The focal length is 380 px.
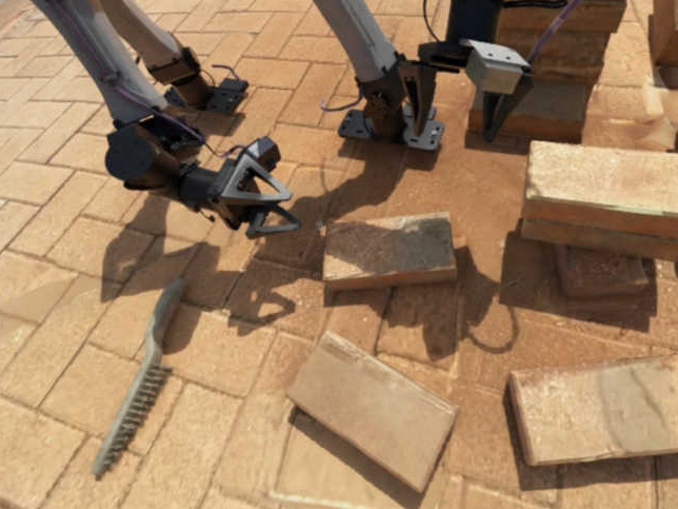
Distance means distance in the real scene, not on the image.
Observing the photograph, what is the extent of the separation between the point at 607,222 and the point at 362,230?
34.1cm

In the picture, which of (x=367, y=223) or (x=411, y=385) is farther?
(x=367, y=223)

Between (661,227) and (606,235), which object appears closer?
(661,227)

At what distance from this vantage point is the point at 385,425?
47.1cm

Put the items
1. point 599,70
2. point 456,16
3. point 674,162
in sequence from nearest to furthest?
point 456,16 → point 674,162 → point 599,70

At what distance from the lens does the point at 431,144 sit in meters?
0.65

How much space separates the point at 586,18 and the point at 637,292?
0.42 metres

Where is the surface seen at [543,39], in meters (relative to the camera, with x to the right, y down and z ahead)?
(0.190, -0.198, 0.305)

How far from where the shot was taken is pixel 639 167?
15.99 inches

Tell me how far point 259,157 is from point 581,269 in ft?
1.56

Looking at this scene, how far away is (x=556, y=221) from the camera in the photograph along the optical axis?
459mm

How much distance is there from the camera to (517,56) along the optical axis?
332 millimetres

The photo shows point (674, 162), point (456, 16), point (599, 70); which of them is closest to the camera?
point (456, 16)

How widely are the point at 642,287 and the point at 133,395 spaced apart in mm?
716

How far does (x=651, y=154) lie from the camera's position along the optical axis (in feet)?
1.34

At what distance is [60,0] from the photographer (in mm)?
478

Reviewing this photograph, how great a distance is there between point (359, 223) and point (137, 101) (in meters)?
0.34

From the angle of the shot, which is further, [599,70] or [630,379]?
[599,70]

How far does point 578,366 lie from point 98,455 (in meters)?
0.62

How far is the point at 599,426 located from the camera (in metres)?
0.40

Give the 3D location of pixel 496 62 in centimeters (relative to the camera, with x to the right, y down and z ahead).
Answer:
(14.9, -17.9, 31.9)

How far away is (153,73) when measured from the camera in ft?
2.46

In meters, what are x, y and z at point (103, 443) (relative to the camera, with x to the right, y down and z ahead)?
(-0.299, 0.243, 0.593)
